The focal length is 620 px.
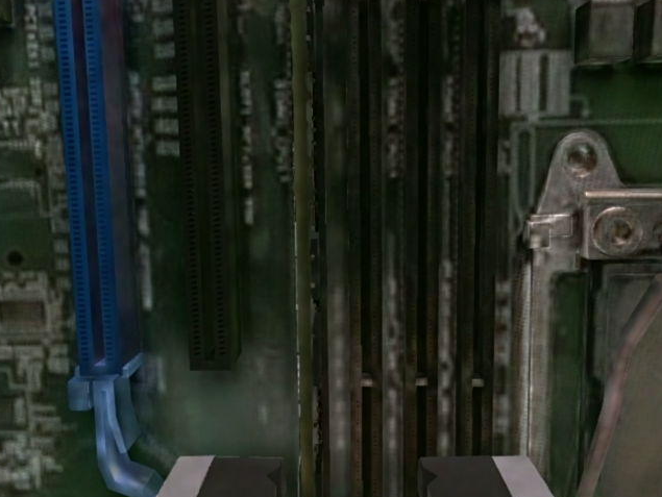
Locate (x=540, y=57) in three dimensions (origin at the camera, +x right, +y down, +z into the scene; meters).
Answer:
(0.037, -0.034, 0.112)

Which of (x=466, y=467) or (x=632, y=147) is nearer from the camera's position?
(x=466, y=467)

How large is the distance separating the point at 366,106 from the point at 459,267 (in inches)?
1.33

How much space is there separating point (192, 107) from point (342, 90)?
0.091ft

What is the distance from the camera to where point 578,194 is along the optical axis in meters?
0.113

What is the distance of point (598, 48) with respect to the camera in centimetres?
10.5

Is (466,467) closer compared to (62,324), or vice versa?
(466,467)

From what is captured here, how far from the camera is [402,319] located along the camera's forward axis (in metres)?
0.118

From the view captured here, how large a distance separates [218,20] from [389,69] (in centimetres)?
3.1

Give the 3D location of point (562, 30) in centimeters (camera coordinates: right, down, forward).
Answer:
(4.1, -3.8, 11.1)

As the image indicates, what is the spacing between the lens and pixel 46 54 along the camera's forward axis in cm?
11.3

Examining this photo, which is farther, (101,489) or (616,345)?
(101,489)

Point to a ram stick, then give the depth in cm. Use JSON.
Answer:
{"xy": [305, 225], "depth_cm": 8.3}

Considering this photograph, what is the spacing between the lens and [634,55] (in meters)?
0.111

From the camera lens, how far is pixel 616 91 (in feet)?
0.368

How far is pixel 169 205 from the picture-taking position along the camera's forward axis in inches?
4.58

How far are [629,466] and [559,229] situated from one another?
0.156 feet

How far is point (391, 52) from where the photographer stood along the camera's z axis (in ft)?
0.367
